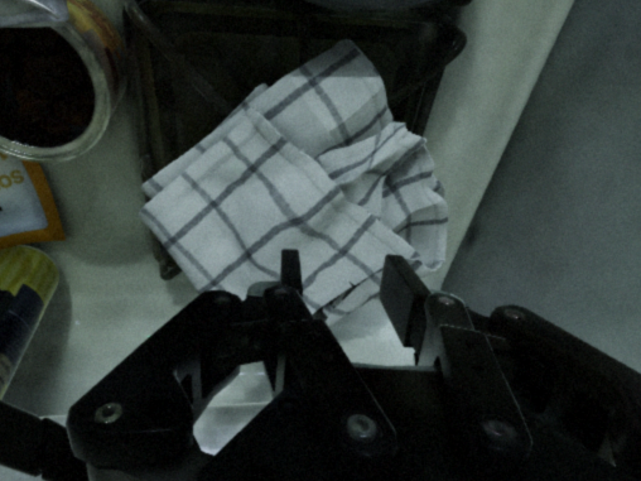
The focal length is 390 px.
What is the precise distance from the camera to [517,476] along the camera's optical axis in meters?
0.075

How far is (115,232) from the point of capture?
1.045ft

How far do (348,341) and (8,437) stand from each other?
1.104 ft

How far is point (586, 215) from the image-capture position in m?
0.307

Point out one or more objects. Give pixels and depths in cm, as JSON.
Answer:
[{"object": "open can", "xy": [97, 44], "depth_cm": 19.2}, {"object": "yellow drink can", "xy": [9, 304], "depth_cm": 25.5}, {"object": "stove grate", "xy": [144, 23], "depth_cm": 20.3}]

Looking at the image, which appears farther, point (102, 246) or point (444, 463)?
point (102, 246)

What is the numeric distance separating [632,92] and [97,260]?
42.0 cm

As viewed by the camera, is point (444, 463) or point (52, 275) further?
point (52, 275)

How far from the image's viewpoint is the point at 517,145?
14.52 inches

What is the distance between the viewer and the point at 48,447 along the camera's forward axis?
8.7 centimetres

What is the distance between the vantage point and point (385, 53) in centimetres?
29.8

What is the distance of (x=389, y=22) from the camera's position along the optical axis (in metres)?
0.272

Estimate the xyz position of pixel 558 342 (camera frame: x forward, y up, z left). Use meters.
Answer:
(0.113, -0.028, -0.063)

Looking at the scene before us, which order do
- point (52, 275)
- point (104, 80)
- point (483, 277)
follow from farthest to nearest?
point (483, 277)
point (52, 275)
point (104, 80)

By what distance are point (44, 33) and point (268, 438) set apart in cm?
23.7

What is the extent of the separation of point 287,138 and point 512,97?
0.614ft

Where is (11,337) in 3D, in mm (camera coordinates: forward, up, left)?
(246, -68, 215)

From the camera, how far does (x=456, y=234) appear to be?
38.2cm
